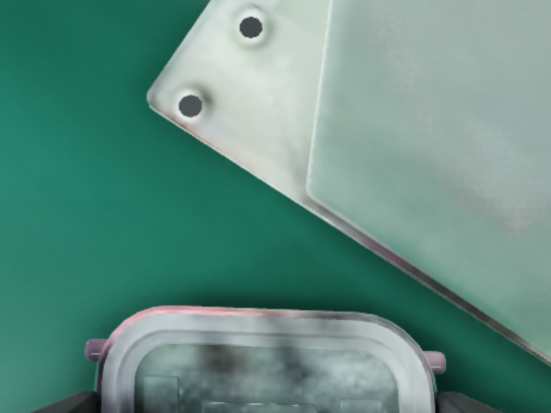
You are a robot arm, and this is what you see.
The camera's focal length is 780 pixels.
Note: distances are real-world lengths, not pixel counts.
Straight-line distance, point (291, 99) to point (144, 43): 0.028 m.
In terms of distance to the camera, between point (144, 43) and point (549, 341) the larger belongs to point (144, 43).
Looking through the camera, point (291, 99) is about 0.128 m away.
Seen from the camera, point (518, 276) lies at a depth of 0.093 m.
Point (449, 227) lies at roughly 0.093 m from the camera.
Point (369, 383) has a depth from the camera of 0.108 m.
